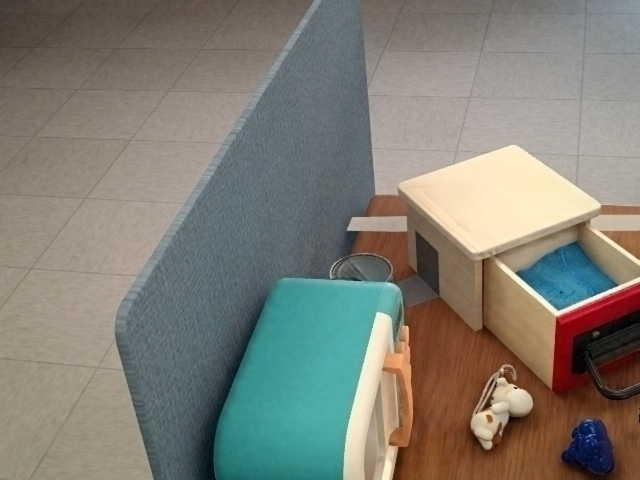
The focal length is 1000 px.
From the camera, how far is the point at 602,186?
94.15 inches

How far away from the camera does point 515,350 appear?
0.951 metres

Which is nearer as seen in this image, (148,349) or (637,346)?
(148,349)

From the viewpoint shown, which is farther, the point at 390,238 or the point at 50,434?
the point at 50,434

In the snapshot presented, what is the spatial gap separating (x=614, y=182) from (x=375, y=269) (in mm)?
1553

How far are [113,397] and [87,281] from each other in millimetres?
411

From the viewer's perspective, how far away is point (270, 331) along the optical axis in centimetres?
78.0

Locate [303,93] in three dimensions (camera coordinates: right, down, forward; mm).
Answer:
(-16, -140, 954)

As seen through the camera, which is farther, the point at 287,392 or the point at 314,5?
the point at 314,5

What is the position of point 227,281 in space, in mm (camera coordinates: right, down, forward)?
(-71, 32, 772)

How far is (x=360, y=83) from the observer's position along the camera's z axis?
1.197 m

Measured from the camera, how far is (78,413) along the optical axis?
75.38 inches

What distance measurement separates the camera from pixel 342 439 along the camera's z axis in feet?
2.243

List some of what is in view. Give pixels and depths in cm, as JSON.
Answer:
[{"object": "white brown toy", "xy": [519, 401], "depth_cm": 86.7}, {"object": "wooden cabinet", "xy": [495, 190], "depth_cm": 100.8}, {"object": "teal toy microwave", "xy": [340, 395], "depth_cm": 71.3}]

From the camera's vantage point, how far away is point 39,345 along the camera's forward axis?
2.097 meters

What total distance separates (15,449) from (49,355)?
0.262 meters

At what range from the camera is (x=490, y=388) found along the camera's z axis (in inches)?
34.77

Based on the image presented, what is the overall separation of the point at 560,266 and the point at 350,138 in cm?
31.1
